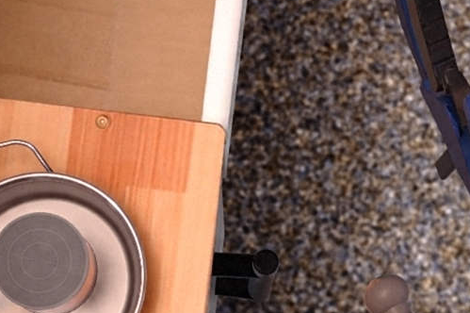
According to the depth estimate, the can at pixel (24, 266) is 91.8 cm from the camera.
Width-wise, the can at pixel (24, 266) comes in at 4.4 cm.
